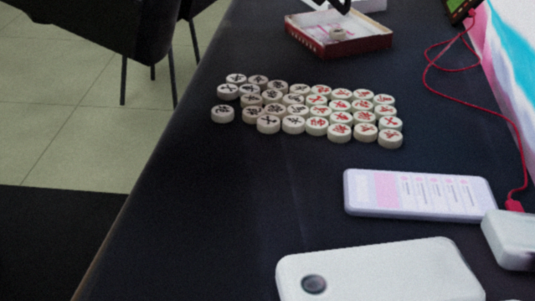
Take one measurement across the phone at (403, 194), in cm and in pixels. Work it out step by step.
Actual size ≈ 14.4 cm
Endpoints: (343, 191), (495, 201)
Size in the image = sqrt((495 - 343)^2 + (201 - 191)^2) = 152 px
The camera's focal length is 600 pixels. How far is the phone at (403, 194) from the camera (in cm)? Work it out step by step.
Distance = focal length * actual size / size in the image = 600 * 14.4 / 152 = 56.8 cm
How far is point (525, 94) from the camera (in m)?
0.632
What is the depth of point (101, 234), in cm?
122.9
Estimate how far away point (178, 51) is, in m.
2.669
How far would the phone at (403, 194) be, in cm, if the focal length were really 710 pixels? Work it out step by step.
Distance = focal length * actual size / size in the image = 710 * 14.4 / 152 = 67.3 cm
